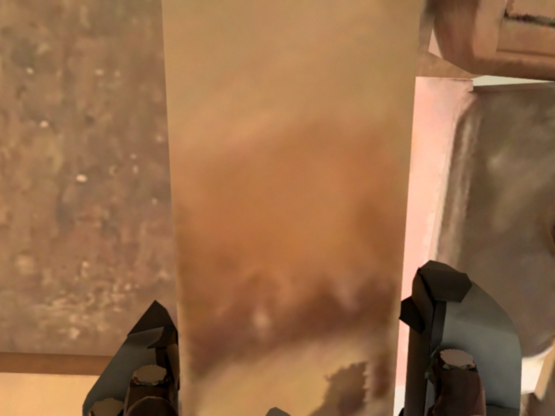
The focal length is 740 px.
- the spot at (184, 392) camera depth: 0.178 meters.
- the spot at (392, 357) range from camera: 0.187 meters.
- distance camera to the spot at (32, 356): 0.387 meters.
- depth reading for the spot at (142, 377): 0.159 meters.
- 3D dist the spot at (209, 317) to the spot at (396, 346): 0.049 meters.
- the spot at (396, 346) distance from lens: 0.186 meters.
